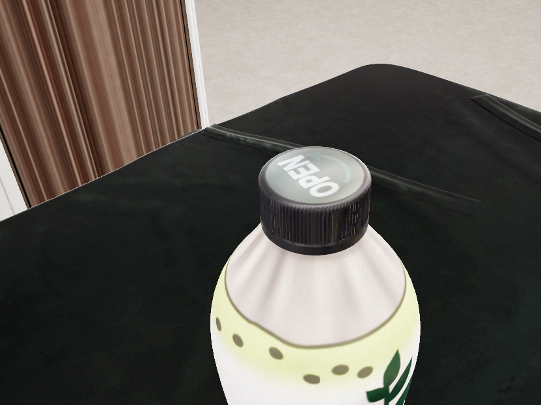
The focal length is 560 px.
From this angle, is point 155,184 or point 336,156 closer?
point 336,156

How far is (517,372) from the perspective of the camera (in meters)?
0.318

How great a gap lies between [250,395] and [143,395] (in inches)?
6.76

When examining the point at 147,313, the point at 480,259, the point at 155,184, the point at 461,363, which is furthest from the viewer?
the point at 155,184

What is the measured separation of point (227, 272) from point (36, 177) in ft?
2.731

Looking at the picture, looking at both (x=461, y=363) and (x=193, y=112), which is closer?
(x=461, y=363)

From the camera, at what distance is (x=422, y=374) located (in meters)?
0.319

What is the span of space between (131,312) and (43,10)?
2.131ft

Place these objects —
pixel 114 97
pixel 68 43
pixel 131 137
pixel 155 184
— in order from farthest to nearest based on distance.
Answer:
pixel 131 137
pixel 114 97
pixel 68 43
pixel 155 184

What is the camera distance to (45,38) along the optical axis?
0.857m

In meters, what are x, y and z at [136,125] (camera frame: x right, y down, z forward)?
(-0.265, -0.153, 1.096)

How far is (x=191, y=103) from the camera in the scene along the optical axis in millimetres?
1241

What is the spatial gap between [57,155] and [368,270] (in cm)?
88.2

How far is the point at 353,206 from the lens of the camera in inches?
5.58

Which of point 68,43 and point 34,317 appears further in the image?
point 68,43

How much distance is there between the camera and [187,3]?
1.125m

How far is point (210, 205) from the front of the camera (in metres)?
0.453

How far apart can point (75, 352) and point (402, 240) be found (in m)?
0.236

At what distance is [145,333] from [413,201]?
23.1 centimetres

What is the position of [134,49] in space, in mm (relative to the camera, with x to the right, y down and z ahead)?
(-253, -286, 1033)

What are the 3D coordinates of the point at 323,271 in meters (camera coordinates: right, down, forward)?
(0.014, 0.018, 0.150)

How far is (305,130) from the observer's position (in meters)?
0.542

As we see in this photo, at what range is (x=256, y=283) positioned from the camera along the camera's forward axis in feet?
0.517
